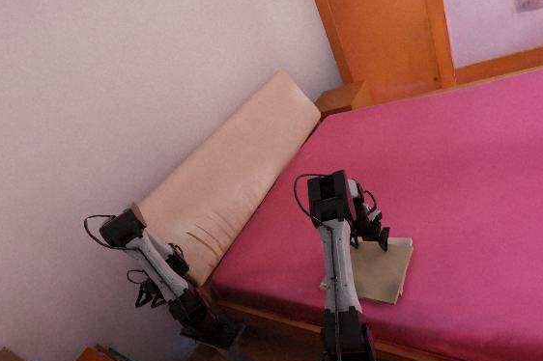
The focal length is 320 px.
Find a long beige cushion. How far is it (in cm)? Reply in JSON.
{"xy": [230, 154], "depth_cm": 171.4}
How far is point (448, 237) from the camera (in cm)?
102.5
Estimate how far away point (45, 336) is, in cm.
111.8
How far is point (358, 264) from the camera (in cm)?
106.0
